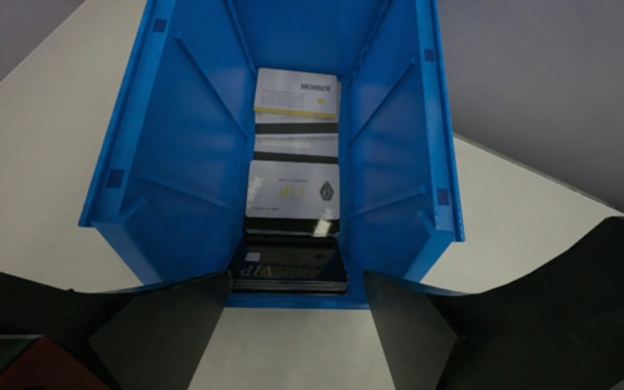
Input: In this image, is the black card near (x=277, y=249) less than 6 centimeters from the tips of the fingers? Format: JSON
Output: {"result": true}
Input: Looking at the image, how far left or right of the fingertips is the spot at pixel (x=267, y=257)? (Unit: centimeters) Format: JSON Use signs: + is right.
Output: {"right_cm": -2.4}
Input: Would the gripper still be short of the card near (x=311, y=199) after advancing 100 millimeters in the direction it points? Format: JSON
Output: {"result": false}
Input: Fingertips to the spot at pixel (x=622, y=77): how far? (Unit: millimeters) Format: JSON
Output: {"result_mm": 292}
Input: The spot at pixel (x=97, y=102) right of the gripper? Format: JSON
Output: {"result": false}
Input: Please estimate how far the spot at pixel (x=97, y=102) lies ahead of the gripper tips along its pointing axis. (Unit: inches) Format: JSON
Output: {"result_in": 5.4}
